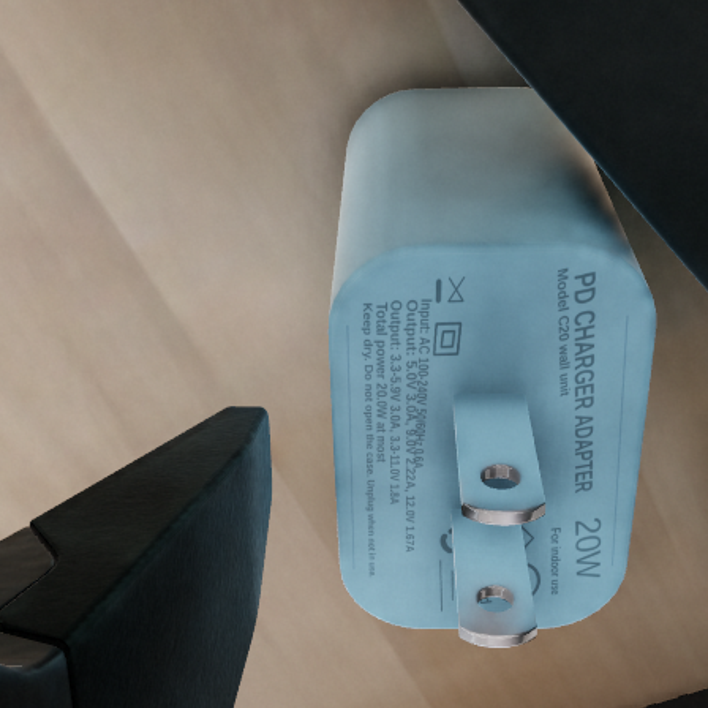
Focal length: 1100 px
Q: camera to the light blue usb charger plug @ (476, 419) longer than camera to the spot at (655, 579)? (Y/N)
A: N
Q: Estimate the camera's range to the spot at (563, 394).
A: 9.6 cm
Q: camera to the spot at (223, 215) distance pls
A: 13.7 cm
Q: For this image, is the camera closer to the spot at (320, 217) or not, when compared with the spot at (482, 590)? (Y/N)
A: N
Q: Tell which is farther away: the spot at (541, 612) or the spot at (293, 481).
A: The spot at (293, 481)
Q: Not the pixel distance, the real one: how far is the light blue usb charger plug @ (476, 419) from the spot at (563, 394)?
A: 0.9 cm
